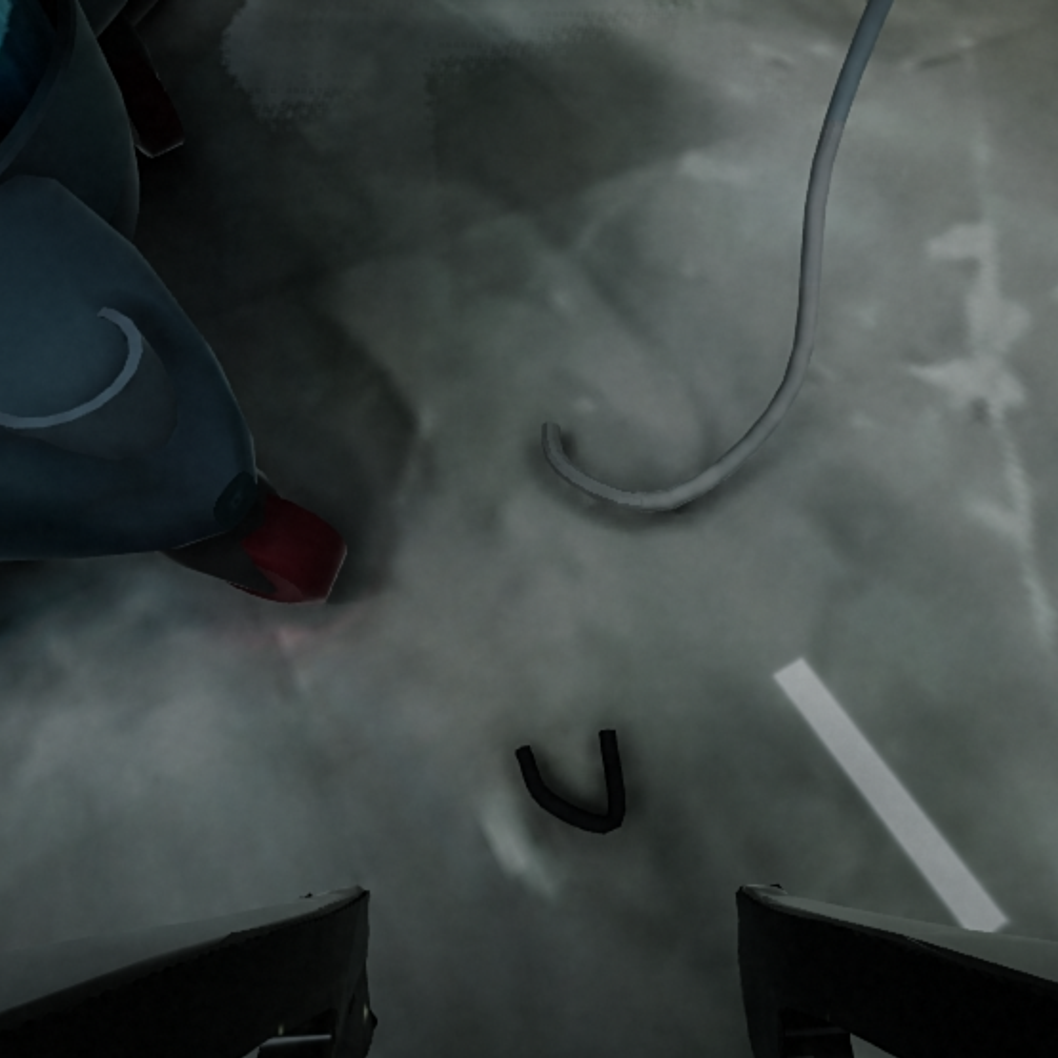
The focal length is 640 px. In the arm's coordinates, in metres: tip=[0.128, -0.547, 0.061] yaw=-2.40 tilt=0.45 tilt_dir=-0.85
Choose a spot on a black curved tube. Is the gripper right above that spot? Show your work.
Black curved tube: pixel (612, 761)
Spot straight below the gripper: (539, 916)
Offset right in the image: about 0.020 m
Offset up in the image: about 0.036 m
Image right, in the arm's axes = (cos(yaw), sin(yaw)) = (cos(-2.40), sin(-2.40)) = (-0.737, -0.675)
Image up, in the arm's axes = (-sin(yaw), cos(yaw)) = (0.675, -0.737)
Move = offset right * image right + offset up * image up = 0.020 * (-0.737, -0.675) + 0.036 * (0.675, -0.737) = (0.010, -0.040) m
Goal = tip + move = (0.128, -0.547) + (0.010, -0.040) = (0.138, -0.587) m
Distance to move = sqrt(0.010^2 + (-0.040)^2) = 0.041 m
Lined up (within 0.02 m)? 0.041 >= 0.02, so no
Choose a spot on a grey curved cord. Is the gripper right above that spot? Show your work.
Grey curved cord: pixel (738, 454)
Spot straight below the gripper: (539, 916)
Offset right in the image: about 0.063 m
Offset up in the image: about 0.125 m
Image right, in the arm's axes = (cos(yaw), sin(yaw)) = (cos(-2.40), sin(-2.40)) = (-0.737, -0.675)
Image up, in the arm's axes = (-sin(yaw), cos(yaw)) = (0.675, -0.737)
Move = offset right * image right + offset up * image up = 0.063 * (-0.737, -0.675) + 0.125 * (0.675, -0.737) = (0.038, -0.135) m
Goal = tip + move = (0.128, -0.547) + (0.038, -0.135) = (0.166, -0.682) m
Distance to move = sqrt(0.038^2 + (-0.135)^2) = 0.140 m
Lined up (within 0.02 m)? 0.140 >= 0.02, so no
